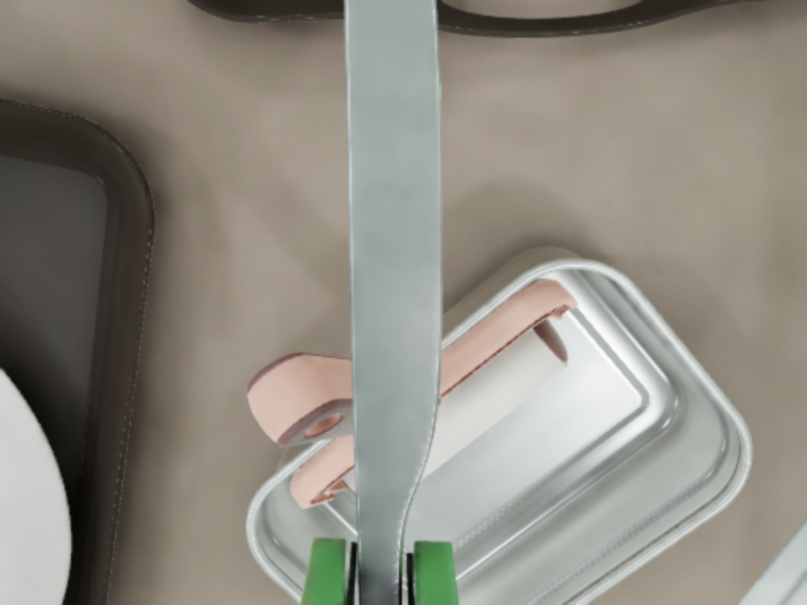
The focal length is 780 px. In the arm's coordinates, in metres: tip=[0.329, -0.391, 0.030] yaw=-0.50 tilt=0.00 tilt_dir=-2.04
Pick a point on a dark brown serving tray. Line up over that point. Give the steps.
Dark brown serving tray: at (667, 8)
Where the gripper would land: (387, 402)
Offset right in the picture: about 0.099 m
Offset up in the picture: about 0.117 m
Picture right, in the arm's axes = (cos(yaw), sin(yaw)) = (cos(-0.50), sin(-0.50)) = (0.878, -0.479)
Picture up, in the arm's axes = (-sin(yaw), cos(yaw)) = (0.479, 0.878)
Move = offset right * picture right + offset up * picture up = 0.099 * (0.878, -0.479) + 0.117 * (0.479, 0.878) = (0.143, 0.055) m
Goal = tip + move = (0.329, -0.391) + (0.143, 0.055) = (0.472, -0.336) m
Distance to move = sqrt(0.143^2 + 0.055^2) = 0.153 m
Lined up to begin with (within 0.02 m)? 0.153 >= 0.02, so no
